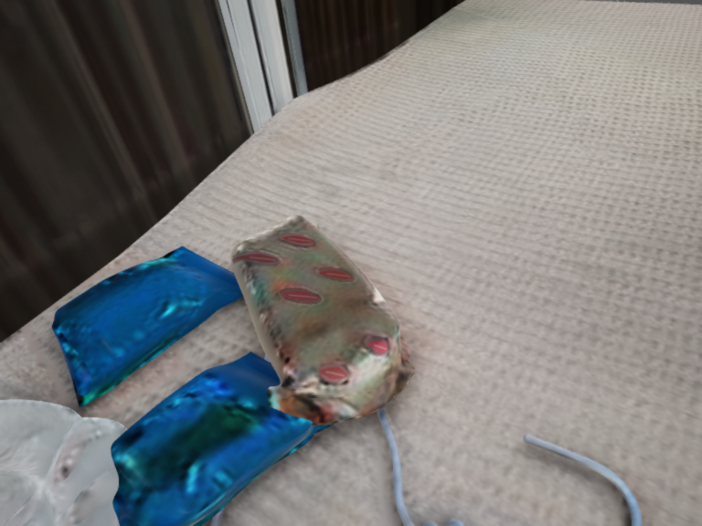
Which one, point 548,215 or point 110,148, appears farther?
point 110,148

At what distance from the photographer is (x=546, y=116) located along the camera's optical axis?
51.9 cm

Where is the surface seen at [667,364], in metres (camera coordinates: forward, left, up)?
(0.272, -0.175, -0.056)

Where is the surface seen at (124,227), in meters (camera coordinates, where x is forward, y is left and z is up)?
(0.581, 0.267, 0.042)

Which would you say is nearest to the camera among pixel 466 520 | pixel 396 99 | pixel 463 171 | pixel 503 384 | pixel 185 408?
pixel 466 520

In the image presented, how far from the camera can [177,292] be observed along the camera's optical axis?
1.070ft

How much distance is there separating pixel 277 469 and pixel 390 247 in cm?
18.5

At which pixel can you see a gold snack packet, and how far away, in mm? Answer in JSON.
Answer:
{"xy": [356, 339], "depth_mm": 260}

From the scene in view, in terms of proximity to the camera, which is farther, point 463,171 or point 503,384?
point 463,171

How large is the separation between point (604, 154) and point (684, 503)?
320 millimetres

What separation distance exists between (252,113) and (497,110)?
27.6cm

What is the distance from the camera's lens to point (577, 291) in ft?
1.053

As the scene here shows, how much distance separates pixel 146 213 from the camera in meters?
0.585

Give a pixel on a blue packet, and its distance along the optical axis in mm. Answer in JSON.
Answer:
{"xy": [114, 344], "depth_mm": 295}

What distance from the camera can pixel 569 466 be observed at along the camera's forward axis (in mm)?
235

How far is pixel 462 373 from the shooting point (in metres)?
0.281

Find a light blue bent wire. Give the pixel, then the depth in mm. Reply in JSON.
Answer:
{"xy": [573, 455], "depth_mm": 233}

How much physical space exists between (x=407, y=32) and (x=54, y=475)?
113.0 cm

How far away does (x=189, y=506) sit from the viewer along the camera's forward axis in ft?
0.705

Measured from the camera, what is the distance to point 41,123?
48.5 cm
